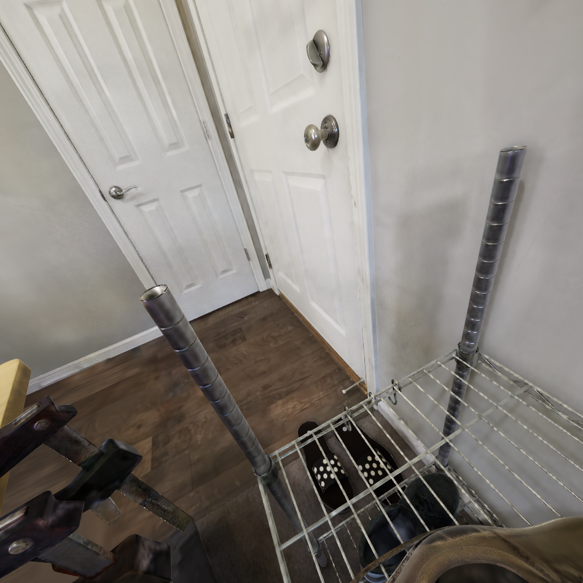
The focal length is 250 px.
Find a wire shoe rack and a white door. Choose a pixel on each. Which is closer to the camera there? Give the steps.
Wire shoe rack: at (486, 270), depth ≈ 32.4 cm
White door: at (121, 69), depth ≈ 111.0 cm
Compare the depths: 32.4 < 111.0
Answer: wire shoe rack
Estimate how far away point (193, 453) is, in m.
0.980
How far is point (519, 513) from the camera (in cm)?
25.3
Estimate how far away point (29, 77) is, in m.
1.012
